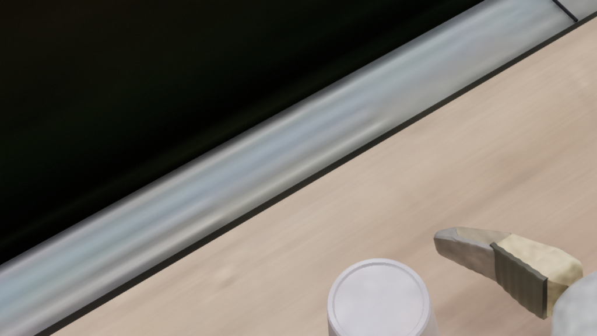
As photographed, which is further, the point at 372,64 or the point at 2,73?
the point at 372,64

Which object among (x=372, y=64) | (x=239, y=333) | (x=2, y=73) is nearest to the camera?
(x=239, y=333)

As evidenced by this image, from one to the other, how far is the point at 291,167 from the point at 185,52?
0.168m

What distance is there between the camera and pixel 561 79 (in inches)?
26.04

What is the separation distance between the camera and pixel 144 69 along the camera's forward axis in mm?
687

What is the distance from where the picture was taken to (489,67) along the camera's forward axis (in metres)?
0.732

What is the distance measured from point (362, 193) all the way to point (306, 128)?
13.3cm

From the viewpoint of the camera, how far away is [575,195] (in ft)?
1.876

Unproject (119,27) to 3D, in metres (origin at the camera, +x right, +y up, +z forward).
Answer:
(-0.175, 0.137, 0.643)

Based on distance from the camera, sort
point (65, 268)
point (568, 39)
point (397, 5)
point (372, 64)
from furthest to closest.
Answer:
1. point (397, 5)
2. point (372, 64)
3. point (568, 39)
4. point (65, 268)

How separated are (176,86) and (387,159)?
0.251 m

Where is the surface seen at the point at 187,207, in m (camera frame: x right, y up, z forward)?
(-0.114, -0.040, 0.674)

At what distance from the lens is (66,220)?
760 mm

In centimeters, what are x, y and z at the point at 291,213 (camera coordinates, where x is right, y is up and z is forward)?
(-0.7, -4.2, 61.3)

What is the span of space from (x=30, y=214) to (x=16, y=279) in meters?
0.099

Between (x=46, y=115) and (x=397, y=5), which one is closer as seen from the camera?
(x=46, y=115)

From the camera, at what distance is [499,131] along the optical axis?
0.632m

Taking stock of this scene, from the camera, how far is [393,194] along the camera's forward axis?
60.6cm

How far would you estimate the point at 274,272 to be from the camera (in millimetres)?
575

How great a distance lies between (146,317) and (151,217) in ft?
0.434

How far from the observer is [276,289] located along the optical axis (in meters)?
0.564

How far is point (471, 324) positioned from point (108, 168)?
0.438 meters

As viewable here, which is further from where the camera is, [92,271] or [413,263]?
[92,271]
